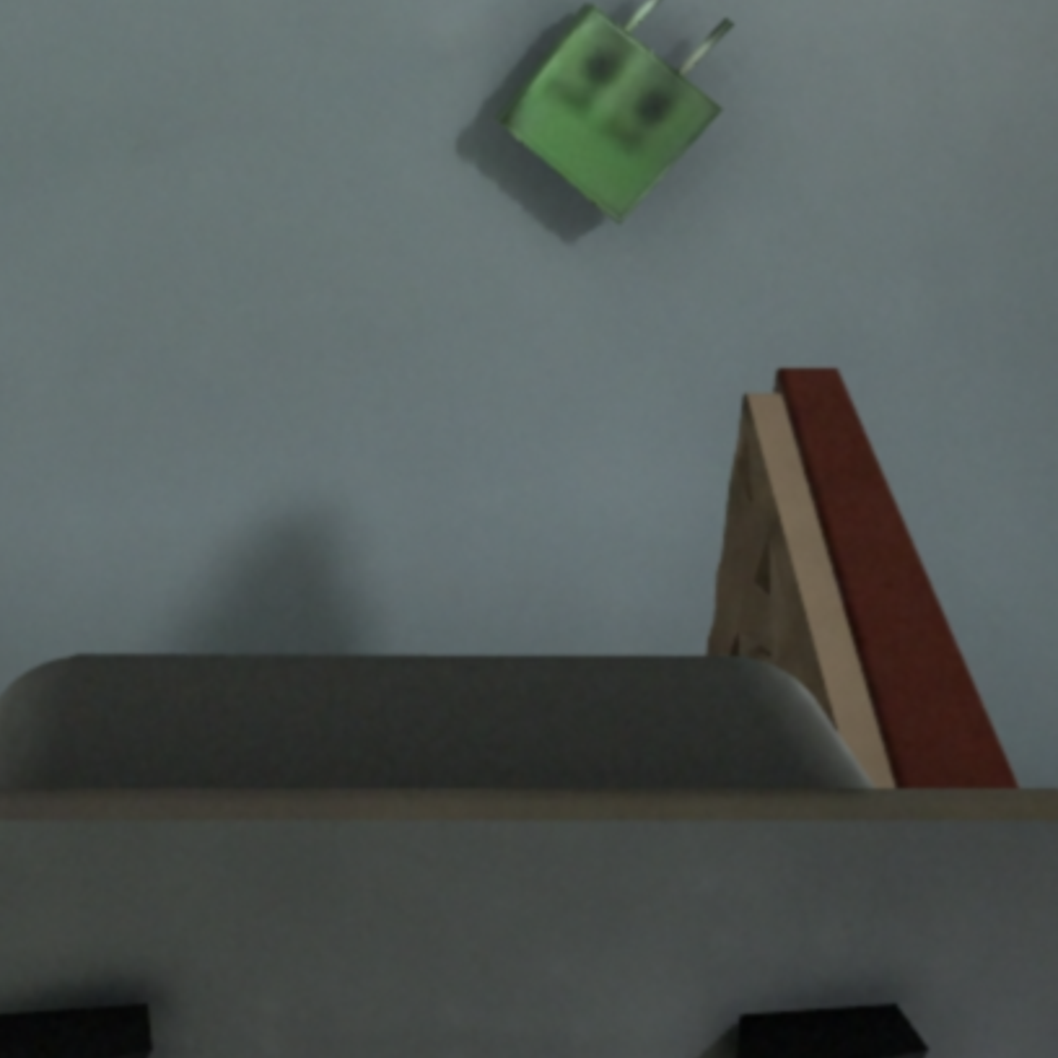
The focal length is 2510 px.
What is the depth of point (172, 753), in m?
0.062
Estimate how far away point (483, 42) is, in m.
0.198
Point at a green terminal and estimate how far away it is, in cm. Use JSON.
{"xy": [626, 92], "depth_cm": 19.1}
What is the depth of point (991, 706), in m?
0.205
